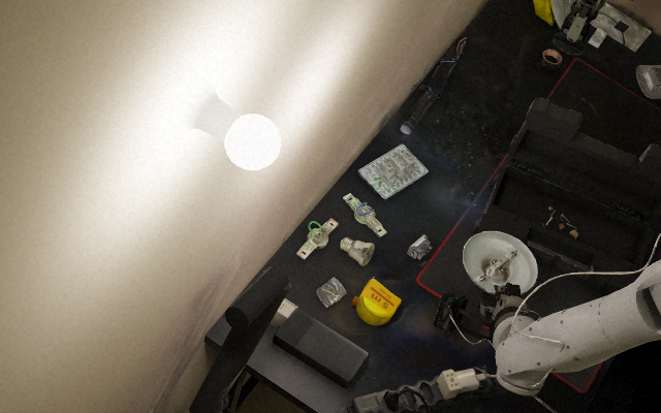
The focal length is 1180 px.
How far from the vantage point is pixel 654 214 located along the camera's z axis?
7.336ft

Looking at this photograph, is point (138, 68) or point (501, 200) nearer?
point (138, 68)

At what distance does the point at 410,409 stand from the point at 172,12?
1040 millimetres

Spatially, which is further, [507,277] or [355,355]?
[507,277]

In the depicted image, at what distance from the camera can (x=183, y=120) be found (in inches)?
48.75

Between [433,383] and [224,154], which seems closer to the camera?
[224,154]

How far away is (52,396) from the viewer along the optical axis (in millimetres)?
1411

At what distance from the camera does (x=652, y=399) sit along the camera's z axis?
9.054ft

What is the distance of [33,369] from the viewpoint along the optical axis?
4.236 feet

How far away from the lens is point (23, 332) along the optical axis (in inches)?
47.15

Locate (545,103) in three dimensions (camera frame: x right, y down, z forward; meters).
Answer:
(0.387, -0.185, 2.116)

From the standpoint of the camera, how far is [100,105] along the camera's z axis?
1.042m

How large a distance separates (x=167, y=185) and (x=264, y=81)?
19.5 centimetres

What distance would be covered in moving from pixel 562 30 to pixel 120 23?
4.577 feet

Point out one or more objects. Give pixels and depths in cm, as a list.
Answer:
- black tool case (546, 132): 215.6 cm
- dark cylinder (426, 99): 232.2 cm
- white ceiling lamp holder (508, 263): 211.5 cm
- cream socket (359, 210): 216.2 cm
- white plug adapter (470, 380): 194.3 cm
- black box (306, 346): 196.6 cm

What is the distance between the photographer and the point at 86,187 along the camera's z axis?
1.122 metres

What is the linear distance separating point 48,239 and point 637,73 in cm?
169.7

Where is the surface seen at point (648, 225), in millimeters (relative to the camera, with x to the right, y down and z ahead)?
(606, 36, 2247)
